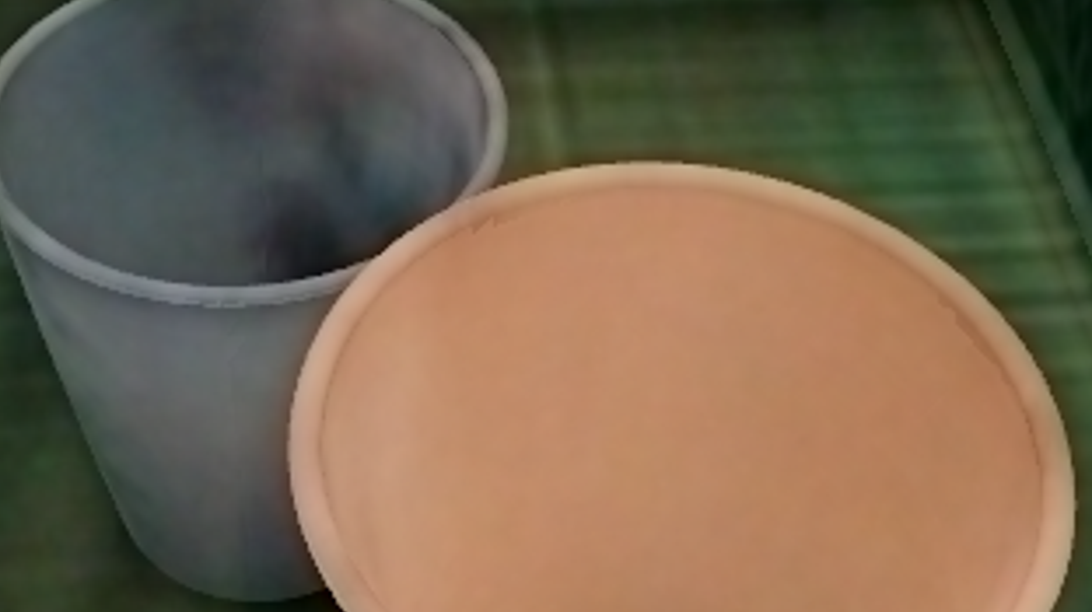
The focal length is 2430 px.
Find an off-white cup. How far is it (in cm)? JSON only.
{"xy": [533, 515], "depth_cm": 32.8}
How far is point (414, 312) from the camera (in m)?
0.30
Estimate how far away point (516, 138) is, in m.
0.48
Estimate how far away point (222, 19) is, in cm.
38.8
